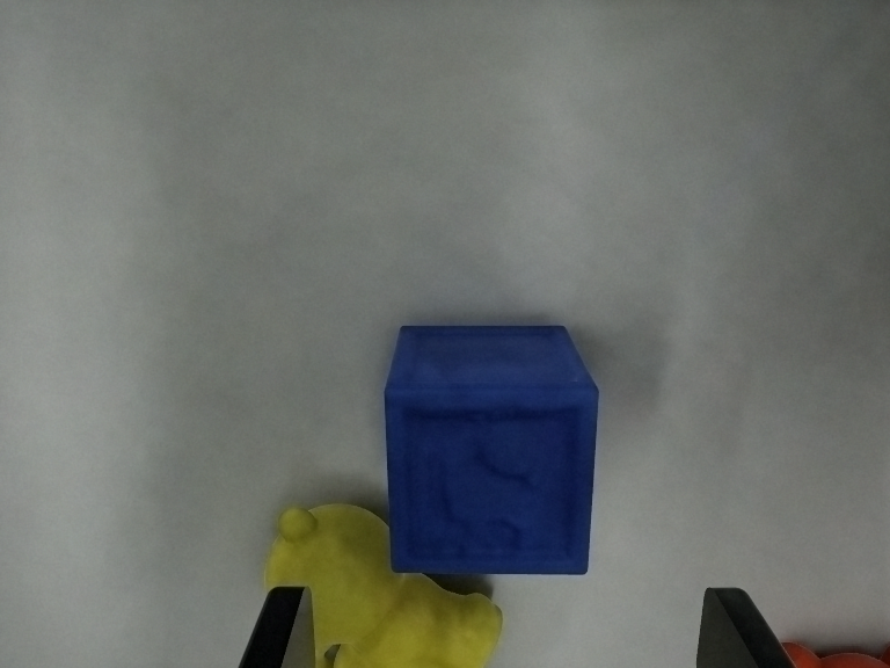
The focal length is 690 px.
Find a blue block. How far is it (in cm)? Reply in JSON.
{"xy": [510, 484], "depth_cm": 17.7}
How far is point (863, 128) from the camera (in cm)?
20.1
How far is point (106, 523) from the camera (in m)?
0.24
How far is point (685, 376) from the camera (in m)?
0.22
